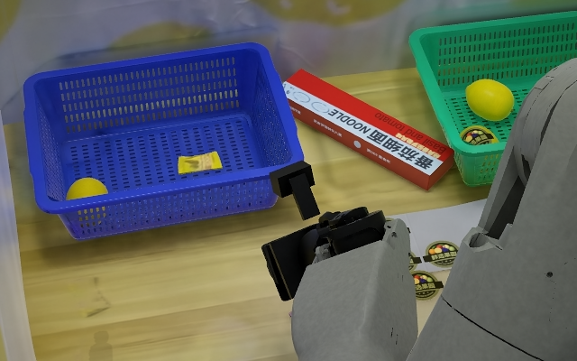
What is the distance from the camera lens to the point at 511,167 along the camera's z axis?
2.619ft

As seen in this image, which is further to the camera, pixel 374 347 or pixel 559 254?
pixel 374 347

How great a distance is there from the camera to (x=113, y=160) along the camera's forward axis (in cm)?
165.6

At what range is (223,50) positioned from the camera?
1.66m

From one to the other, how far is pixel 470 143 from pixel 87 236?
52.1 centimetres

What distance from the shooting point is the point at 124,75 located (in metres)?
1.65

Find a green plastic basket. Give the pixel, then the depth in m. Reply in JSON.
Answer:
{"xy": [455, 109], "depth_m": 1.748}

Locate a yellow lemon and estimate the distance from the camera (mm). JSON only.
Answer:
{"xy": [498, 95], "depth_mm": 1690}

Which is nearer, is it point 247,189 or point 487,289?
point 487,289

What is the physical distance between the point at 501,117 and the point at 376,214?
602 millimetres

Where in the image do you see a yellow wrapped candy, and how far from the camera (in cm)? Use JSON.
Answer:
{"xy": [196, 166], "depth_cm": 164.2}

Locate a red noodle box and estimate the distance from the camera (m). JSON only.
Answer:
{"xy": [399, 148], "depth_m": 1.644}

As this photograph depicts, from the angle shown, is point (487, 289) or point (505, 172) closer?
point (487, 289)

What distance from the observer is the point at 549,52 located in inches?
69.55

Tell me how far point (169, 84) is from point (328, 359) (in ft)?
2.46

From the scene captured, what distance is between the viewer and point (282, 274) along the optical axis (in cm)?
127.4

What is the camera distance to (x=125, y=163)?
5.418 ft

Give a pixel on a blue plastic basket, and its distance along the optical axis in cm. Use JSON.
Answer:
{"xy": [126, 166], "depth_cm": 164.8}

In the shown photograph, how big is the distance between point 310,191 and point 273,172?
46mm

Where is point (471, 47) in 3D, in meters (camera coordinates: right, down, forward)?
(0.272, -0.197, 1.734)

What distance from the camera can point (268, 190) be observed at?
1558 mm

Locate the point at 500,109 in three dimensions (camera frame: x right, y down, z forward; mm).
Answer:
(307, -102, 1692)
